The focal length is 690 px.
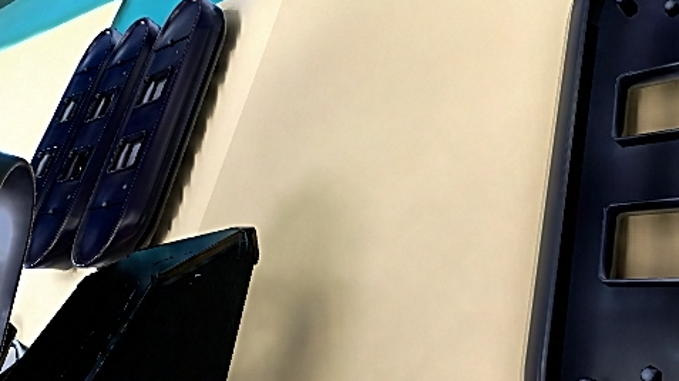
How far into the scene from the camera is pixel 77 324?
0.069 m

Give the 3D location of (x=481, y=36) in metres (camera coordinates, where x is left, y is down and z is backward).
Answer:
(-0.050, -0.054, -0.234)

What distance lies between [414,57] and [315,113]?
0.179 ft

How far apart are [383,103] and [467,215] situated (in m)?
0.071

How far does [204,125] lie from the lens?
14.25 inches

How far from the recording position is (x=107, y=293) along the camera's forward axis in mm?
73

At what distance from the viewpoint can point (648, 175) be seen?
0.160 meters

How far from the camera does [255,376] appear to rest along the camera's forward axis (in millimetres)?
251

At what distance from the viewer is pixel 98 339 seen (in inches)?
2.64

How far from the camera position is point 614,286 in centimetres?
15.5

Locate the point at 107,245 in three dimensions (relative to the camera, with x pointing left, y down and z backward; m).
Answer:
(0.100, 0.024, -0.337)

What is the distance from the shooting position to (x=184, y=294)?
7.9 cm

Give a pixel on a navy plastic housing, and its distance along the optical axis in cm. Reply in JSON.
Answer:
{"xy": [148, 148], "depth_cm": 35.0}

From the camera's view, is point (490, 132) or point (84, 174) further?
point (84, 174)

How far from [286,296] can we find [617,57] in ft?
0.467

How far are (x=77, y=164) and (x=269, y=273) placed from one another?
20.3 cm

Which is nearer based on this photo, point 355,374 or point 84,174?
point 355,374
